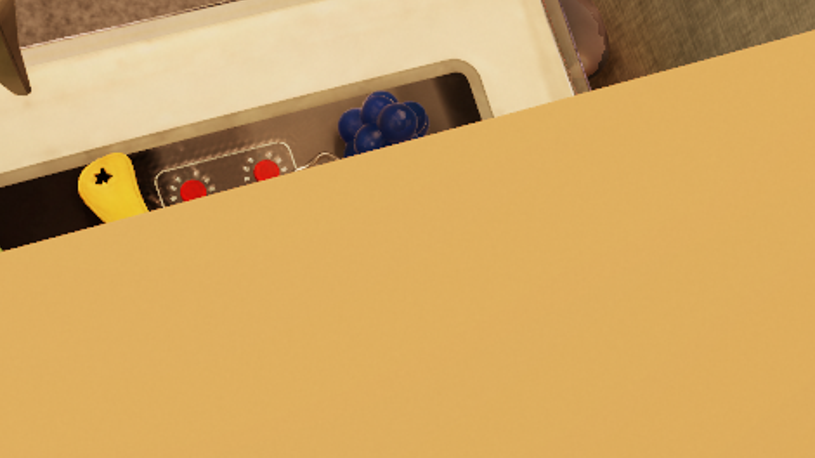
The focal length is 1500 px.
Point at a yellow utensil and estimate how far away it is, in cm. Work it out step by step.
Location: (125, 189)
Endpoints: (81, 199), (136, 180)
Span in the image = √((136 - 81)² + (199 - 180)²) = 58 px
Real span ≈ 2.6 cm
Distance from the camera = focal length · real span / span in the image = 1500 · 2.6 / 58 = 67.2 cm
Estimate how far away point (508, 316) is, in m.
0.281
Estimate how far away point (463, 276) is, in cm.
28.0
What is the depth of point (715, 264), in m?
0.295
